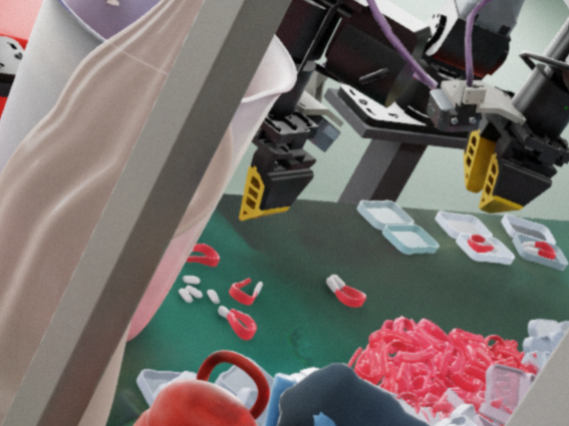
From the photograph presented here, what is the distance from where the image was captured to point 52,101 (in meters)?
1.207

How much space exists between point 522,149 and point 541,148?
0.78 inches

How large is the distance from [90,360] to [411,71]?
553 millimetres

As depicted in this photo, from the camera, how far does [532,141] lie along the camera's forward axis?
1.595 meters

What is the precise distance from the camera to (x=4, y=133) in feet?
4.124

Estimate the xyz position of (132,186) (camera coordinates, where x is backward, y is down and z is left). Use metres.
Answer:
(-0.896, -0.013, 0.078)

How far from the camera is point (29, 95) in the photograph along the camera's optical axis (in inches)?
48.24

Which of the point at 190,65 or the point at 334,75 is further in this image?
the point at 334,75

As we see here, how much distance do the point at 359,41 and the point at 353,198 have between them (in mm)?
642

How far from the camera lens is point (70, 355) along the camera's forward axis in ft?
3.052

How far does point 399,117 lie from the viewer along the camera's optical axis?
192.2 centimetres

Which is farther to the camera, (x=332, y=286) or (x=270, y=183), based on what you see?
(x=332, y=286)

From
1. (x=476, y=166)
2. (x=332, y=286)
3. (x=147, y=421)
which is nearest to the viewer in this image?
(x=147, y=421)

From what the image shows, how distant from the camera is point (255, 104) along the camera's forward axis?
47.84 inches

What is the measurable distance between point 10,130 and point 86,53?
10.5 centimetres

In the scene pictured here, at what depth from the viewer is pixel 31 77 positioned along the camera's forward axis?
1224 millimetres

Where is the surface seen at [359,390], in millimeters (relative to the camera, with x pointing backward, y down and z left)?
(-646, 66, -28)
